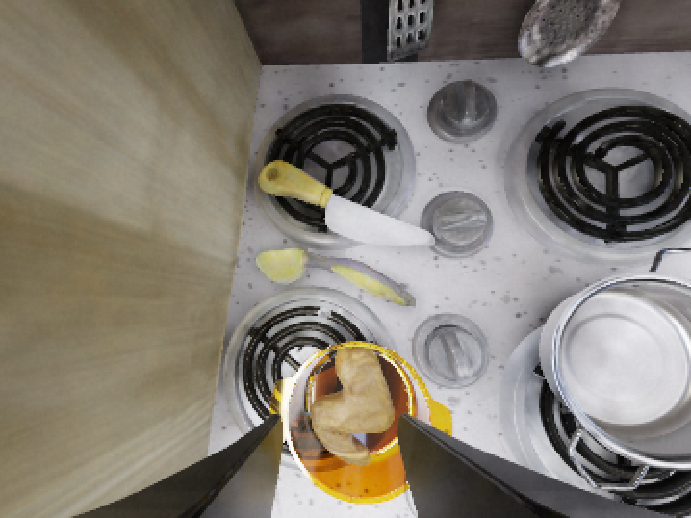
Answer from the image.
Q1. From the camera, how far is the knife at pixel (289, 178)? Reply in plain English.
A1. The knife at pixel (289, 178) sits about 0.218 metres away.

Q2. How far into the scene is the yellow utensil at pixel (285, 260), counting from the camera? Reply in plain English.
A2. It's 0.239 metres away.

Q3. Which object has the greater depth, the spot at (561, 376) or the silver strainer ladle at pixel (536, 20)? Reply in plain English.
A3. The silver strainer ladle at pixel (536, 20), I'd say.

